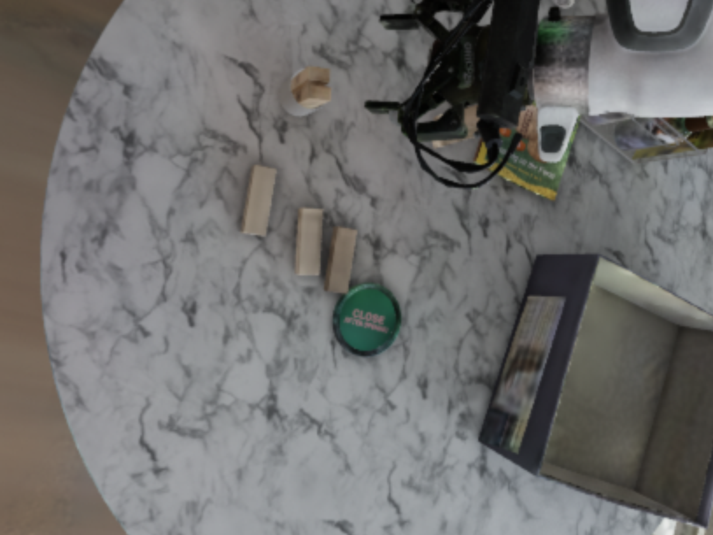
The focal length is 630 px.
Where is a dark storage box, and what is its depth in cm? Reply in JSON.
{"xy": [582, 335], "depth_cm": 89.4}
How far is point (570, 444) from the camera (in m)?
0.872
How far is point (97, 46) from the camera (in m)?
0.635
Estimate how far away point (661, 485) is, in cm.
89.4
